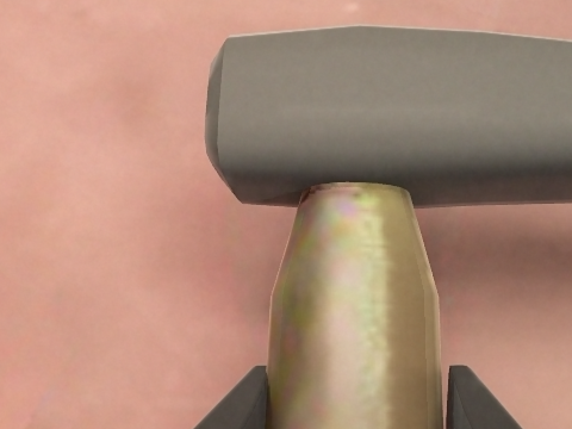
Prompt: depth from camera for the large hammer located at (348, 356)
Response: 9.9cm.

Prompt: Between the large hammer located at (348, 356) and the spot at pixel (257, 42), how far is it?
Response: 5.2cm.

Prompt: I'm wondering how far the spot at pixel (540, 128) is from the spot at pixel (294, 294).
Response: 4.5cm.

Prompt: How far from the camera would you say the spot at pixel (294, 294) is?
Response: 10.5cm.

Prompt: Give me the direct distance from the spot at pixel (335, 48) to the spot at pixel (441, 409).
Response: 5.8cm.

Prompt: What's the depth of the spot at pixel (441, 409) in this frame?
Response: 10.3cm.

